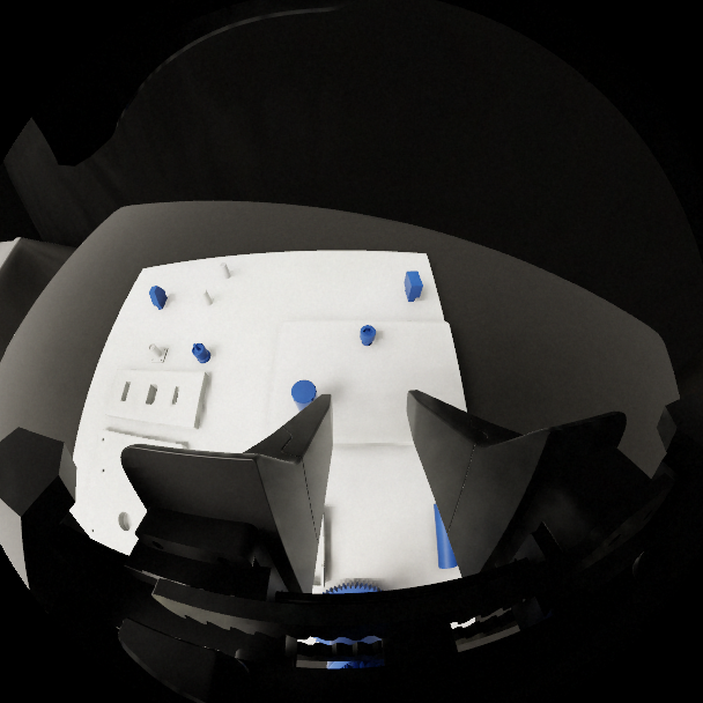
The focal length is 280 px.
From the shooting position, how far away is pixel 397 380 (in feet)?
0.687

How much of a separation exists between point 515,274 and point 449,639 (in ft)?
1.237

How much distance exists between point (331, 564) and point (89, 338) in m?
0.385

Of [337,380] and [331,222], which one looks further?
[331,222]

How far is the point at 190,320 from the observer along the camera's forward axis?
0.832 feet

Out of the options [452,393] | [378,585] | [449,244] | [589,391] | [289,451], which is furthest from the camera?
[449,244]

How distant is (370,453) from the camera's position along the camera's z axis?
19.4 centimetres

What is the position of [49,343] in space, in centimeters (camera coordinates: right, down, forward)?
(-47.3, -1.4, 24.4)

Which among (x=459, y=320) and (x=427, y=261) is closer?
(x=459, y=320)

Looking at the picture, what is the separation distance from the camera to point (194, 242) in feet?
1.095

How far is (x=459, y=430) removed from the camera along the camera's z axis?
0.218 ft

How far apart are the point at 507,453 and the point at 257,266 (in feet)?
1.004

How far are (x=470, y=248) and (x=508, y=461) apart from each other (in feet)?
1.151

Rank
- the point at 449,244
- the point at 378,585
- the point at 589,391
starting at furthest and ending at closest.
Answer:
the point at 449,244 > the point at 589,391 > the point at 378,585

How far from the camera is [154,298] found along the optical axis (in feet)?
0.810

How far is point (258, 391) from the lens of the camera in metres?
0.217

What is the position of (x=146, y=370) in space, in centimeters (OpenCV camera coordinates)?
(-19.7, 1.8, 21.4)

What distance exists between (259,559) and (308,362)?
0.600 ft

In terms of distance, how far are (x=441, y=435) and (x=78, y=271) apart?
0.630 meters

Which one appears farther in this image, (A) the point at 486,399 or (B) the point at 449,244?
(B) the point at 449,244

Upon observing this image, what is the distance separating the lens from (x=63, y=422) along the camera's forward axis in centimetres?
19.0

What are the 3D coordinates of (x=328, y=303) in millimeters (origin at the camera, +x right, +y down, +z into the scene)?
(-22, -47, 265)

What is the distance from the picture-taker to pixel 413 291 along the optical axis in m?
0.252
